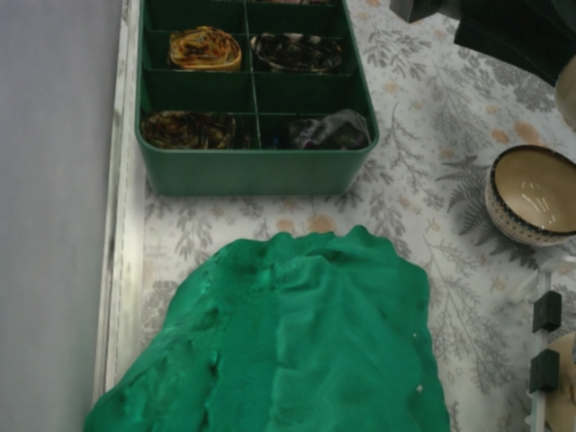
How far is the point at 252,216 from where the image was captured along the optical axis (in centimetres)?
59.7

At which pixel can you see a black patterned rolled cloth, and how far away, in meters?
[298,58], 0.645 meters

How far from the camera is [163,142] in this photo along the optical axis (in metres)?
0.527

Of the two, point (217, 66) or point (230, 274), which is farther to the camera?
point (217, 66)

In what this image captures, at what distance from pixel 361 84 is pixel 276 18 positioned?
0.160 metres

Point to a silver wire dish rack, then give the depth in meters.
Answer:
(549, 364), 0.455 meters

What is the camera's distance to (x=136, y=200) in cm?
60.6

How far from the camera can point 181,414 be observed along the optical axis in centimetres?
42.7

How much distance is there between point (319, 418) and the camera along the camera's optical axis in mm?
411

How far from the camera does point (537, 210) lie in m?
0.643

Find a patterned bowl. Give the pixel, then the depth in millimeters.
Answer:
(535, 209), 644 millimeters

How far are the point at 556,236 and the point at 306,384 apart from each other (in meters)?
0.296

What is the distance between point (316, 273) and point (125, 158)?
27.5 centimetres

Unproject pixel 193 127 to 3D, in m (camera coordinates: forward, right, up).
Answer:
(0.570, -0.093, 0.087)

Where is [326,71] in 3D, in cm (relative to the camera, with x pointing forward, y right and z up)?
(63.4, 4.2, 15.8)

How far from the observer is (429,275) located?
23.09 inches

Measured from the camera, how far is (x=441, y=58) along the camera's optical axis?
0.779 m

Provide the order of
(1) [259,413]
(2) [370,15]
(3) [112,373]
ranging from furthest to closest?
(2) [370,15] > (3) [112,373] > (1) [259,413]

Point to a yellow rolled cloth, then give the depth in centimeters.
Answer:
(219,52), 63.5 centimeters

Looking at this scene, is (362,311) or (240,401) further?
(362,311)

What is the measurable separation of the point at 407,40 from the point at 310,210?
0.324 m
